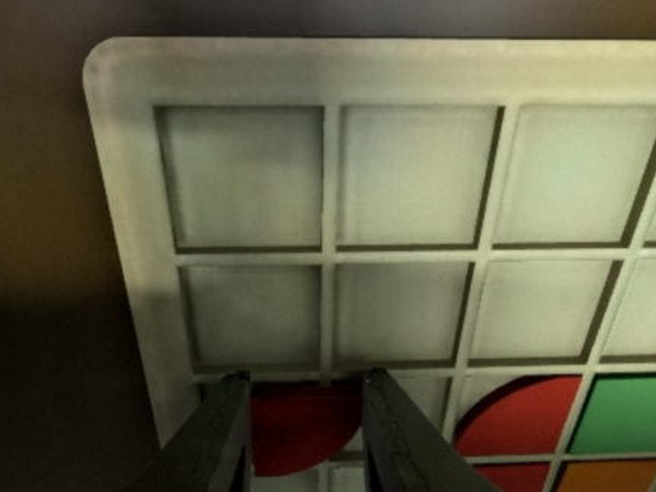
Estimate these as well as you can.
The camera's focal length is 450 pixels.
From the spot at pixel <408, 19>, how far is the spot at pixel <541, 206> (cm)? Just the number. 4.2
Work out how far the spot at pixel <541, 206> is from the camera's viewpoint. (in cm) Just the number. 8.5
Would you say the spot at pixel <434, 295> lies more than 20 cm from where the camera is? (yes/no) No.
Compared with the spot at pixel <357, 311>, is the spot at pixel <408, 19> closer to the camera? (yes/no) Yes.
